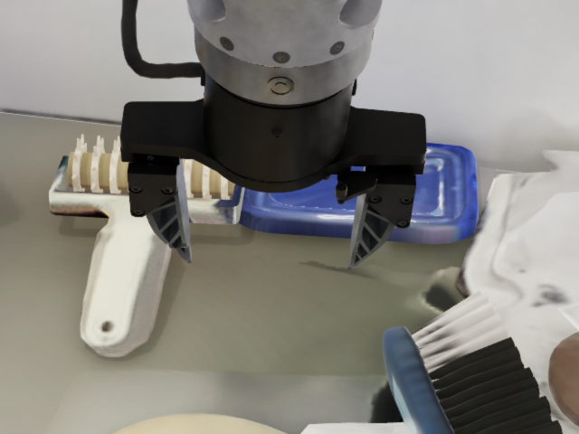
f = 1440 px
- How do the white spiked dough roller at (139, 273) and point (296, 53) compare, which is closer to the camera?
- point (296, 53)
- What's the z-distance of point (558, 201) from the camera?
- ~86.2 cm
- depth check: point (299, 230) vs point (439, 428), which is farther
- point (299, 230)
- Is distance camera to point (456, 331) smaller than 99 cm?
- yes
